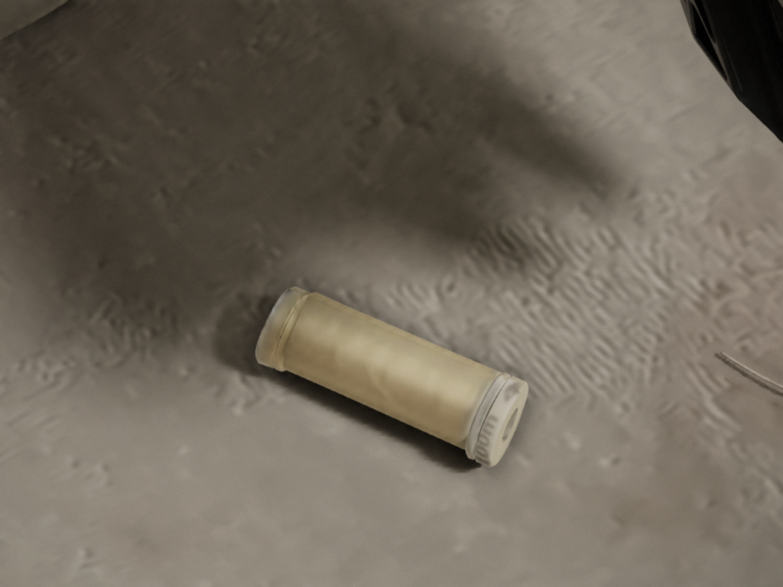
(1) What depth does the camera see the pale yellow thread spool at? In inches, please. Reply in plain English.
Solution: The camera is 17.1 inches from the pale yellow thread spool.
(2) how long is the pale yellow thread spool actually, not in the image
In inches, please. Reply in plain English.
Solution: It measures roughly 2.1 inches.
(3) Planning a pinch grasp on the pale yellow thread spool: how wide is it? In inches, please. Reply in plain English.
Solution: About 0.6 inches.
